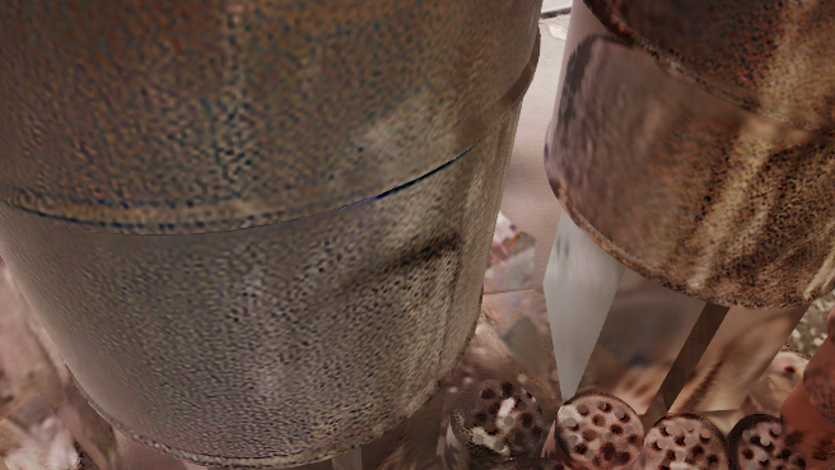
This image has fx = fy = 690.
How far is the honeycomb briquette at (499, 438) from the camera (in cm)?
73.5
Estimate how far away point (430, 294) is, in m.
0.379
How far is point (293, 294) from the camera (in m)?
0.307
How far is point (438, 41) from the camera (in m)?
0.254
